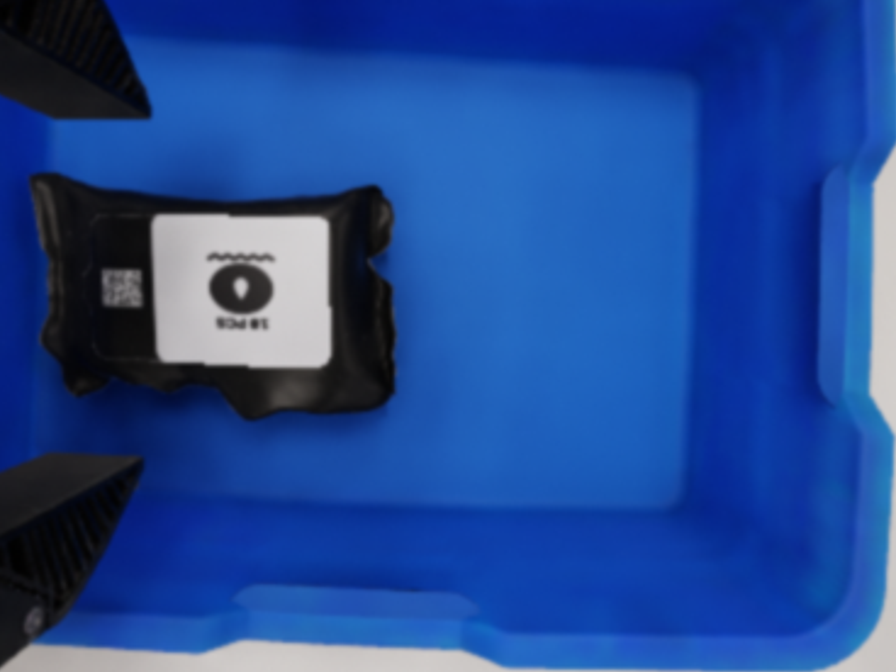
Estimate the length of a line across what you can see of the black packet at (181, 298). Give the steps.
Actual size ≈ 12.9 cm
Edge pixels: (49, 293), (393, 306)
Apparent size = √((393 − 49)² + (306 − 293)²) = 344 px
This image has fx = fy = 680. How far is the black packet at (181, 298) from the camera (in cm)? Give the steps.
Depth = focal length × actual size ÷ apparent size = 680 × 12.9 ÷ 344 = 25.5 cm
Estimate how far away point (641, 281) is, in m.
0.28
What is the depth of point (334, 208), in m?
0.24
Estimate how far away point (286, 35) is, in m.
0.27
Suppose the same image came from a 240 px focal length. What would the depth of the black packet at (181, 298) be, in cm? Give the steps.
Depth = focal length × actual size ÷ apparent size = 240 × 12.9 ÷ 344 = 9.0 cm
